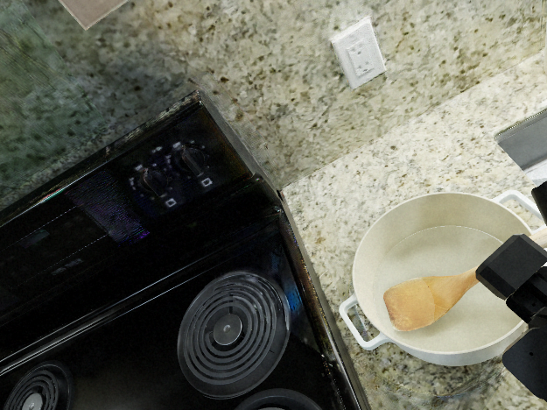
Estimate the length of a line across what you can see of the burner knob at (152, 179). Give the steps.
Physical size: about 4.3 cm
Endpoints: (141, 174), (166, 186)
Apparent size = sqrt((166 - 141)^2 + (186 - 174)^2) = 28 px
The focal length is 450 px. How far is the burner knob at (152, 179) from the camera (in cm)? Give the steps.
Distance from the camera = focal length * physical size / apparent size = 450 * 4.3 / 28 = 69.1 cm
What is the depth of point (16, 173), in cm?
77.1
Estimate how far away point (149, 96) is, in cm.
72.9
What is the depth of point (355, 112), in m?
0.859
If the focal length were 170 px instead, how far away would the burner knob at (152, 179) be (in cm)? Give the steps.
Distance from the camera = focal length * physical size / apparent size = 170 * 4.3 / 28 = 26.1 cm
